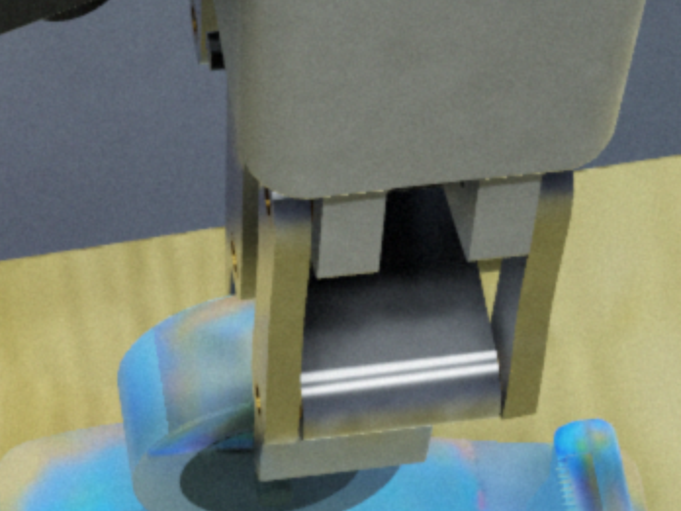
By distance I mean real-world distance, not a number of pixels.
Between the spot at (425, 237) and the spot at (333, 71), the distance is eight centimetres.
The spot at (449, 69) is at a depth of thirty-seven centimetres.
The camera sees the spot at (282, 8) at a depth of thirty-six centimetres.
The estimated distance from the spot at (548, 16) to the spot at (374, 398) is eight centimetres.
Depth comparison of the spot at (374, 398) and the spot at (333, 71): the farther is the spot at (374, 398).
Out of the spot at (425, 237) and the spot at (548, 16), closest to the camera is the spot at (548, 16).
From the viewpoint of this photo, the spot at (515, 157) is thirty-nine centimetres away.
